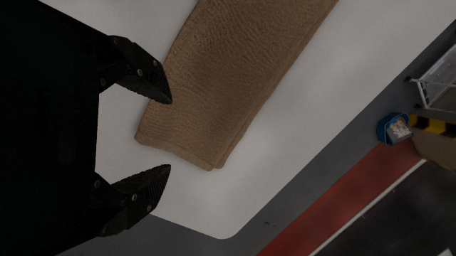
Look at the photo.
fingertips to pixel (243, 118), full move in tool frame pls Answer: The TCP reaches pixel (243, 118) after a tool-frame translation of 8.9 centimetres right, 2.9 centimetres up and 8.6 centimetres forward.
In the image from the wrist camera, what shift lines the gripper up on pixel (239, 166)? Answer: 8.0 centimetres right and 6.6 centimetres down, then it's aligned.
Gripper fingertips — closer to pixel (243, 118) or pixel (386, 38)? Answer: It would be pixel (243, 118).
